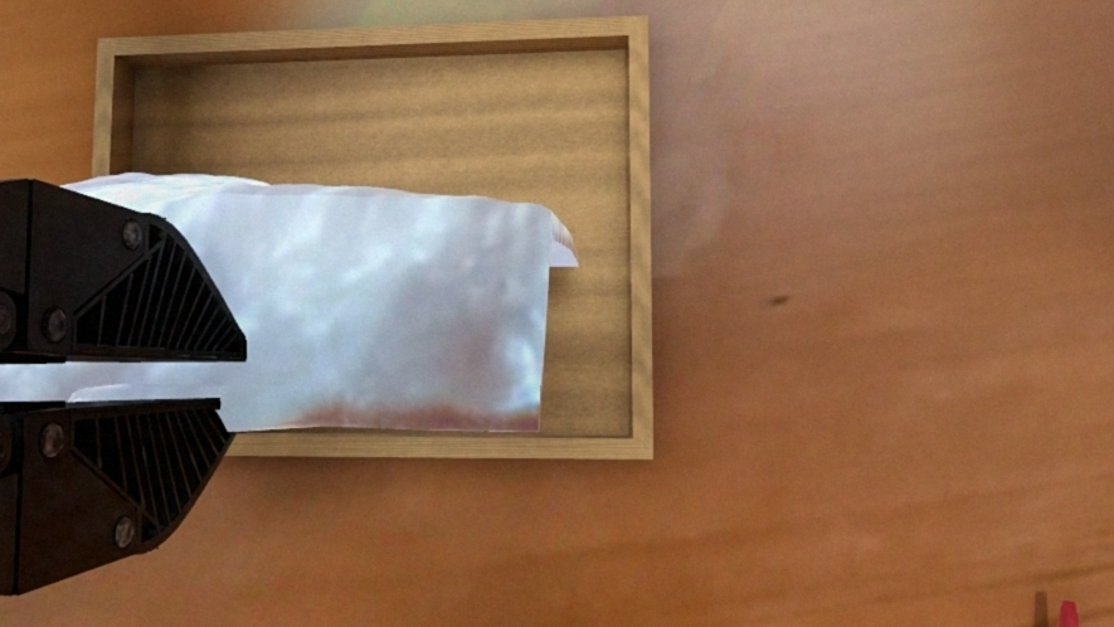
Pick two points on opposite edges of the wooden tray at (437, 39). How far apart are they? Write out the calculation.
Real size ≈ 23.3 cm
Edge pixels: (98, 53), (632, 32)
Size in pixels = √((632 − 98)² + (53 − 32)²) = 534 px
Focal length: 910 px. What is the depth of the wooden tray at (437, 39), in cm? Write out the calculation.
Distance from the camera = focal length × real size ÷ size in pixels = 910 × 23.3 ÷ 534 = 39.7 cm
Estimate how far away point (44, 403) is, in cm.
13.1
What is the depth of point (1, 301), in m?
0.118
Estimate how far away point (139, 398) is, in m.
0.180
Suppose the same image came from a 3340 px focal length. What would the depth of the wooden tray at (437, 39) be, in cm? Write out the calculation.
Distance from the camera = focal length × real size ÷ size in pixels = 3340 × 23.3 ÷ 534 = 145.7 cm
